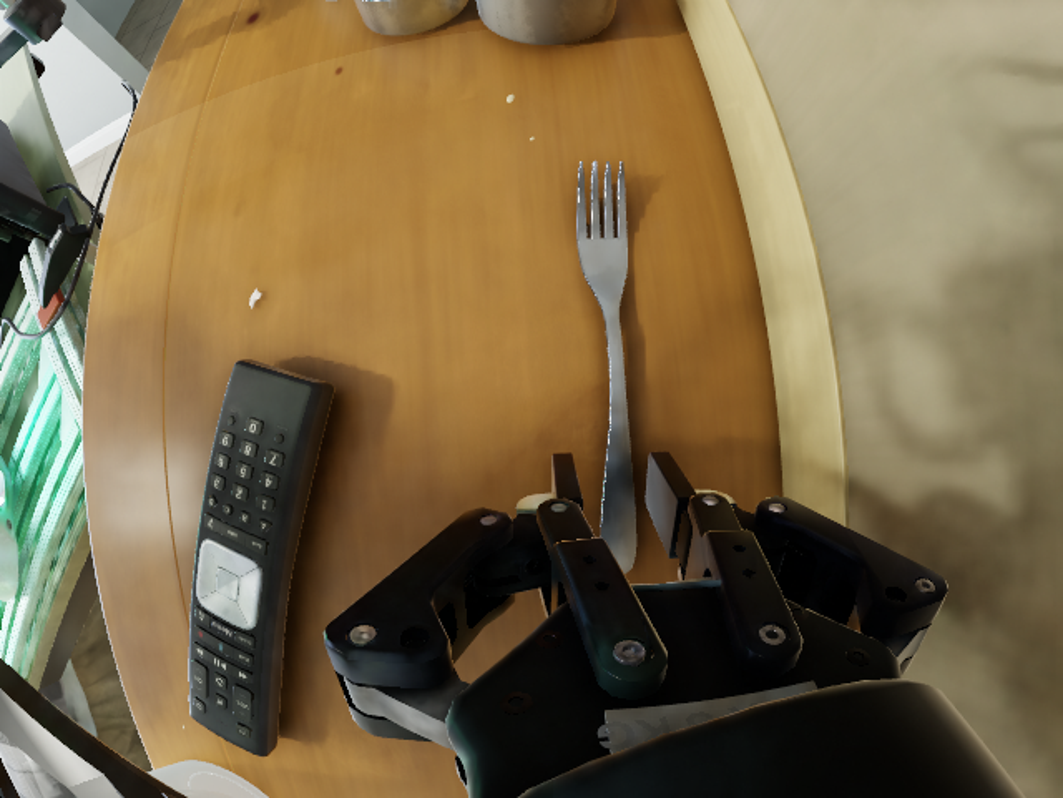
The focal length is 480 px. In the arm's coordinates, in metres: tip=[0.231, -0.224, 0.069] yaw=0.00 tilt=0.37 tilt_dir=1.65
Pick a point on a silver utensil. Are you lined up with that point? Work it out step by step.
Silver utensil: at (602, 280)
Going straight down, the gripper lands at: (601, 473)
Gap right in the picture ≈ 0.001 m
Gap up in the picture ≈ 0.081 m
Picture right, in the arm's axes = (cos(yaw), sin(yaw)) = (cos(0.00), sin(0.00)) = (1.000, 0.000)
Picture up, in the arm's axes = (-sin(yaw), cos(yaw)) = (0.000, 1.000)
Move = gap right * picture right + gap up * picture up = 0.001 * (1.000, 0.000) + 0.081 * (0.000, 1.000) = (0.001, 0.081) m
New position = tip + move = (0.231, -0.224) + (0.001, 0.081) = (0.232, -0.143) m
Distance to move = sqrt(0.001^2 + 0.081^2) = 0.081 m
Lined up (within 0.02 m)? 0.081 >= 0.02, so no
